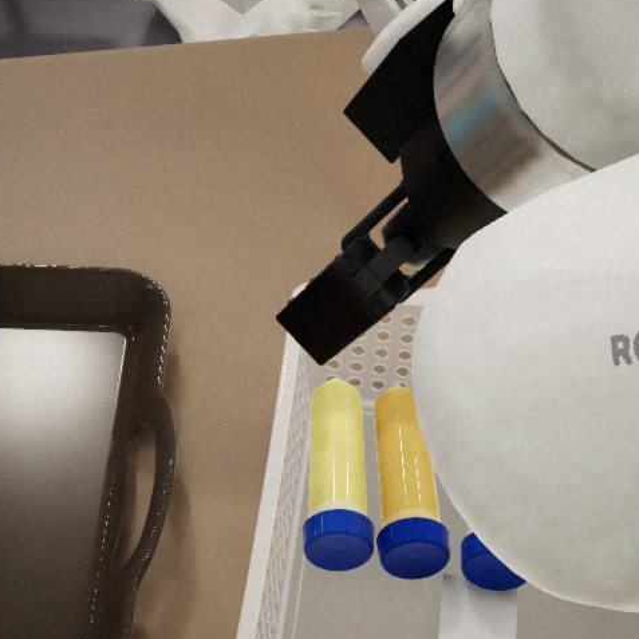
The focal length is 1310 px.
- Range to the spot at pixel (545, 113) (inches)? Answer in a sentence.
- From where the picture was taken, the spot at pixel (545, 113) is about 14.4in away.
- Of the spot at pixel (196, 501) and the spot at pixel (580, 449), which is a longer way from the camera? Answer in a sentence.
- Comparing how far the spot at pixel (196, 501) and the spot at pixel (580, 449) are from the camera, the farther is the spot at pixel (196, 501).
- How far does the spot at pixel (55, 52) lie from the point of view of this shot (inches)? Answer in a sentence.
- The camera sees the spot at pixel (55, 52) at a depth of 93.8in.
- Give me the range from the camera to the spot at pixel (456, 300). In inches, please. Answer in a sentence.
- In this image, the depth of the spot at pixel (456, 300) is roughly 11.2in.
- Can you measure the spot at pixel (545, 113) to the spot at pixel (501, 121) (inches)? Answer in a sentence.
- From the spot at pixel (545, 113) to the spot at pixel (501, 121) it is 0.8in.
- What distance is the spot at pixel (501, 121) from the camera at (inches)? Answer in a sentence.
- Relative to the camera, the spot at pixel (501, 121) sits at a depth of 15.0in.
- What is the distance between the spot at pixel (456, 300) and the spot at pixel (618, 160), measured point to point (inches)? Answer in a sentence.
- A string stretched from the spot at pixel (456, 300) to the spot at pixel (618, 160) would measure 4.2in.
